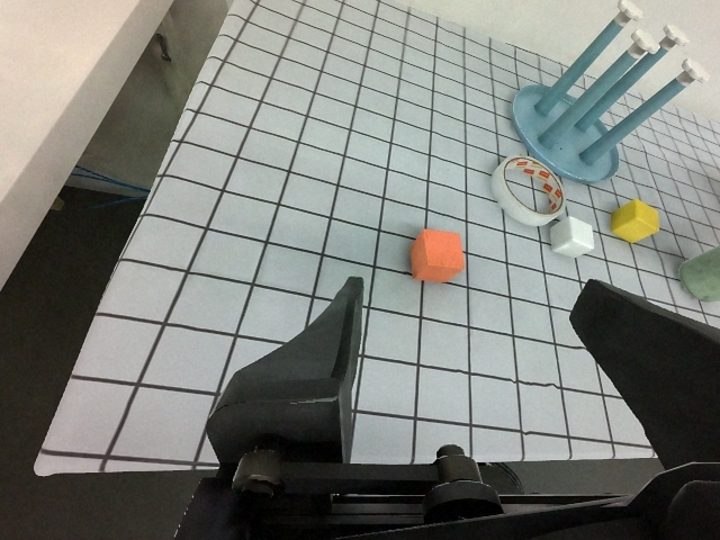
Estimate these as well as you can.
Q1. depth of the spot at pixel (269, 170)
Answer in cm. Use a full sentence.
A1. The spot at pixel (269, 170) lies at roughly 28.2 centimetres from the camera.

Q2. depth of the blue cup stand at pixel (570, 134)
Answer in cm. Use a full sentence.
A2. From where the picture was taken, the blue cup stand at pixel (570, 134) is about 41.7 centimetres away.

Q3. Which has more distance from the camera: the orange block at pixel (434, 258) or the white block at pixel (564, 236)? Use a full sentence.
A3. For the white block at pixel (564, 236) versus the orange block at pixel (434, 258), the deeper object is the white block.

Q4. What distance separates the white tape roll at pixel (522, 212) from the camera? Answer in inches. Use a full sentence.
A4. The white tape roll at pixel (522, 212) appears at a camera distance of 12.4 inches.

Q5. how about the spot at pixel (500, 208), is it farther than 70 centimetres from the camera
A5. No.

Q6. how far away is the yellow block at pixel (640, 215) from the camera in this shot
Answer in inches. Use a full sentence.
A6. In this image, the depth of the yellow block at pixel (640, 215) is roughly 12.9 inches.

